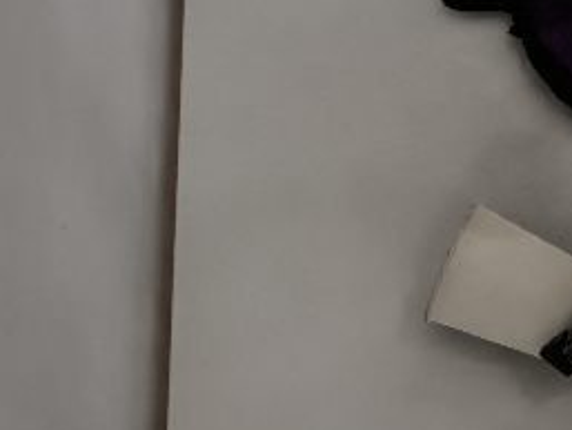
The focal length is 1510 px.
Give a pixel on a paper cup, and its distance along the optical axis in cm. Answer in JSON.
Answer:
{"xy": [559, 290], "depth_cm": 75.8}

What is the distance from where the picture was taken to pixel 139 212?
860 millimetres

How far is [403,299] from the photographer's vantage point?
32.70 inches

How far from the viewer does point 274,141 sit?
888 millimetres

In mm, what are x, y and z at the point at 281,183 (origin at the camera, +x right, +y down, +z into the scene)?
(-3, -18, 875)

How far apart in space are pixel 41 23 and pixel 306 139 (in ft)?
0.772

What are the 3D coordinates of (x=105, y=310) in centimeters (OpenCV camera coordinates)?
(-9.2, 4.9, 77.2)

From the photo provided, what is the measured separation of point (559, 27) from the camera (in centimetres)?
87.4

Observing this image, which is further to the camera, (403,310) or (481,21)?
(481,21)

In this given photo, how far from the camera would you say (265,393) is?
81.8 cm

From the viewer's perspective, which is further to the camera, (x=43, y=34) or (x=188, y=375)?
(x=188, y=375)

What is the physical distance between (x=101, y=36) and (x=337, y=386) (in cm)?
22.5

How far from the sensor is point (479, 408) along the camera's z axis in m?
0.796

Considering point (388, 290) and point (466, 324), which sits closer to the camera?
point (466, 324)

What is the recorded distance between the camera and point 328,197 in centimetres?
86.6

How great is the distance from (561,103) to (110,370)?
0.996 ft

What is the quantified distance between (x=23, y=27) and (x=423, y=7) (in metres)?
0.324

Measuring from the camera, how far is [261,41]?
0.921 meters
